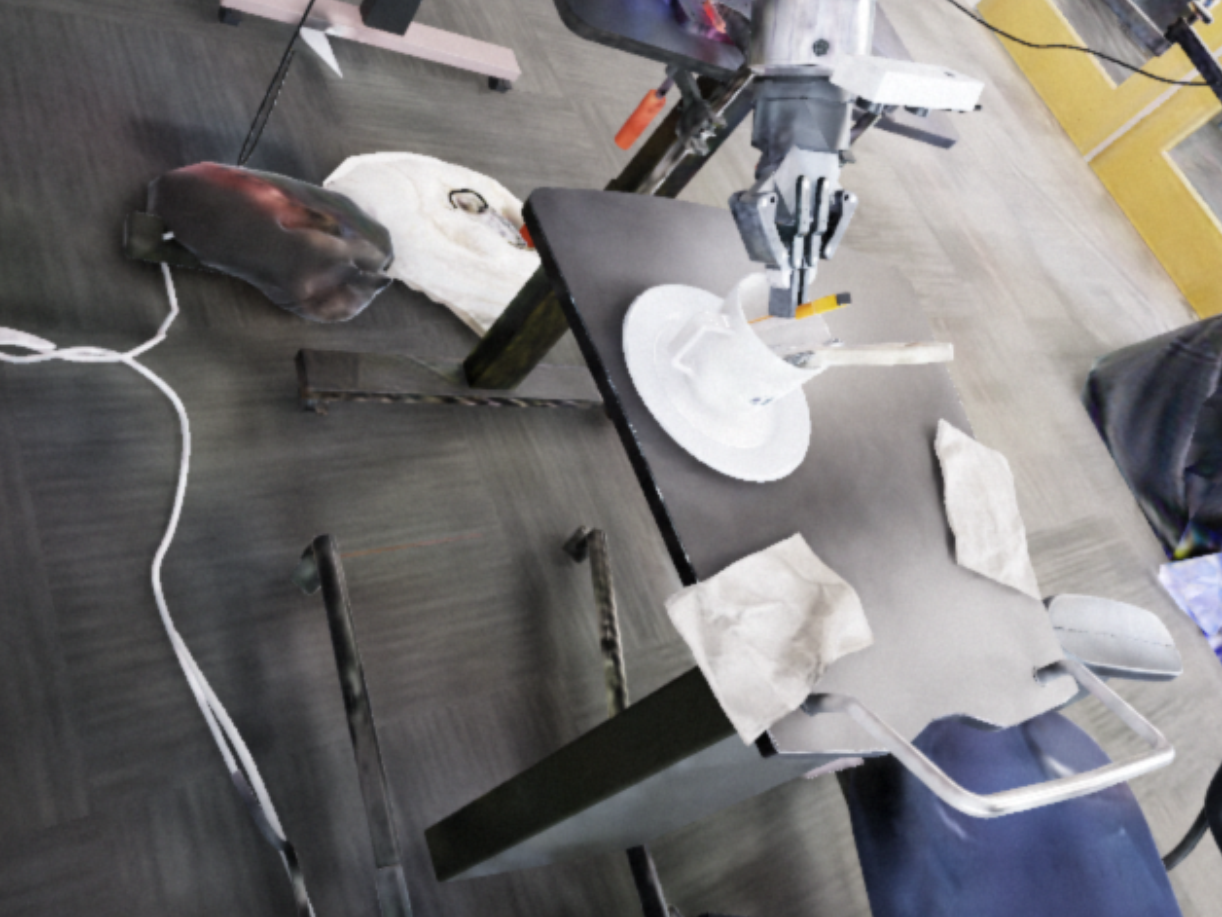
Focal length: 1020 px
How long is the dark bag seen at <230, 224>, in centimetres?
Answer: 37.0 centimeters
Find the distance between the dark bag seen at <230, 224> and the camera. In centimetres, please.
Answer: 145.2 centimeters
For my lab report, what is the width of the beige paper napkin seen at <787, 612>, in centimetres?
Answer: 10.0 centimeters
